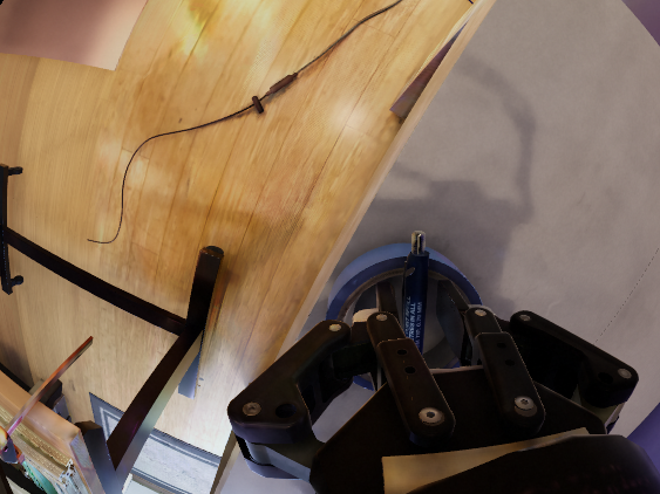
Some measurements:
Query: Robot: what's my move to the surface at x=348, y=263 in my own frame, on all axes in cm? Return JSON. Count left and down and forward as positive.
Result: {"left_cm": 3.5, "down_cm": -0.8, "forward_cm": 2.7}
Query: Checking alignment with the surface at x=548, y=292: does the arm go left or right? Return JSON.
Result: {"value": "right"}
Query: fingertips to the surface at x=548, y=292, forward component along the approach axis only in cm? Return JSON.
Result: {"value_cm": 2.7}
